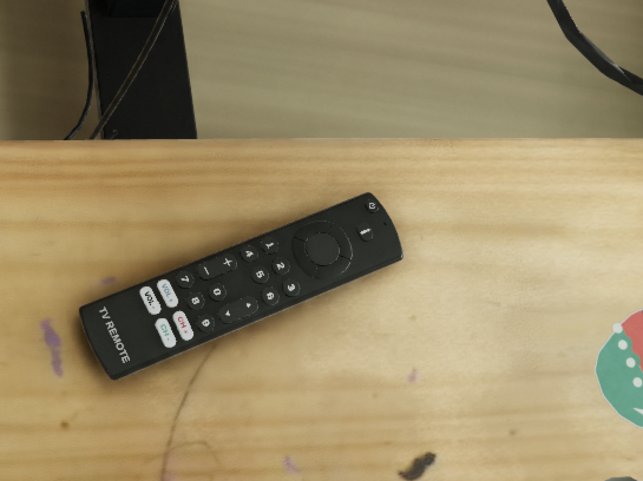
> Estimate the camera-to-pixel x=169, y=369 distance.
About 72.6 centimeters from the camera.
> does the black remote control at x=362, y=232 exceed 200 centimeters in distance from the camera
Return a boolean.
False
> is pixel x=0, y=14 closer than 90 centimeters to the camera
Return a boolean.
False
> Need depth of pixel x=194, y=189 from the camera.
Roughly 75.4 centimeters from the viewpoint.
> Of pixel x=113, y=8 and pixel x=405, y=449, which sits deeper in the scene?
Pixel x=113, y=8 is the farther one.
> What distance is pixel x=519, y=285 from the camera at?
I'd say 78.9 centimeters.
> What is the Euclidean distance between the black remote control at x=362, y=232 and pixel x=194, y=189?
Estimated: 8.3 centimeters.
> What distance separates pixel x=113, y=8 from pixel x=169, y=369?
Roughly 101.8 centimeters in a straight line.
